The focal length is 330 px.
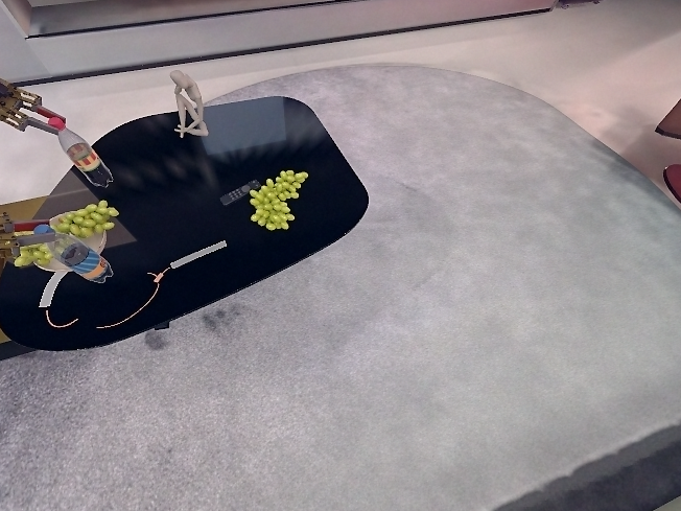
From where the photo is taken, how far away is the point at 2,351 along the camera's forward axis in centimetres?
98.7

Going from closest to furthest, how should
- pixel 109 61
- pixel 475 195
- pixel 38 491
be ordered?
pixel 38 491, pixel 475 195, pixel 109 61

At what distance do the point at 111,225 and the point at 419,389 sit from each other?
1148mm

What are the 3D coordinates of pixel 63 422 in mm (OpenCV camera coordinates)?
(-915, 551, 1046)

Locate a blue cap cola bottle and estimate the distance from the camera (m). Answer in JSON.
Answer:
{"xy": [65, 248], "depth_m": 0.698}

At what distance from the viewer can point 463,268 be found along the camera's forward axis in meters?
1.452

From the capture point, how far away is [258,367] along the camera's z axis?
1.185 m

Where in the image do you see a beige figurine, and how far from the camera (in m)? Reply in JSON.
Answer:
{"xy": [194, 94], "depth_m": 1.041}

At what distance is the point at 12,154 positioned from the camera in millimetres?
1503

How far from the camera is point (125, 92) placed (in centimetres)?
175.7

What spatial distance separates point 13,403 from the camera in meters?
1.053

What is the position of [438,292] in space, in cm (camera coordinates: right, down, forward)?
(40.5, 15.2, 139.0)

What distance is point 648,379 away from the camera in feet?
4.303

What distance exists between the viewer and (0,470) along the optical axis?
97.4cm

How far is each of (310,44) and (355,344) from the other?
1.913 meters

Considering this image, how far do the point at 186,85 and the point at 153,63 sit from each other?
118.9cm

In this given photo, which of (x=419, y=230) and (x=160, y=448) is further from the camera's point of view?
(x=419, y=230)

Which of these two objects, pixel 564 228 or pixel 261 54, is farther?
pixel 261 54

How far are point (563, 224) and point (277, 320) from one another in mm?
1412

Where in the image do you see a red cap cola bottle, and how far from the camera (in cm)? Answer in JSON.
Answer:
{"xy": [73, 147], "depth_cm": 83.7}
